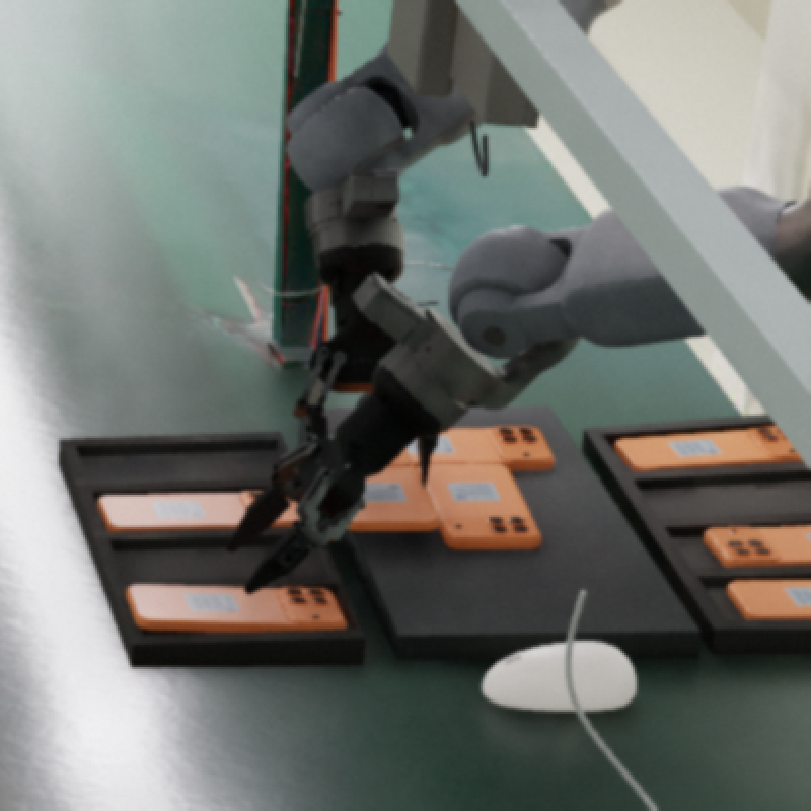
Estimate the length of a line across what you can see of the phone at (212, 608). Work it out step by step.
Actual size ≈ 16.3 cm
Edges: (129, 606), (340, 612)
Size in pixels = sqrt((340 - 129)^2 + (612 - 606)^2) = 211 px
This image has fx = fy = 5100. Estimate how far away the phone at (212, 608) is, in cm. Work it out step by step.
Depth = focal length * actual size / size in pixels = 5100 * 16.3 / 211 = 394.0 cm
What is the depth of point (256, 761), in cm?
370.2
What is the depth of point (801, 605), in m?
3.991
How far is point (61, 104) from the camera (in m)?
5.347
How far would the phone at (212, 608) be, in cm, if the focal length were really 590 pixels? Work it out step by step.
Depth = focal length * actual size / size in pixels = 590 * 16.3 / 211 = 45.6 cm
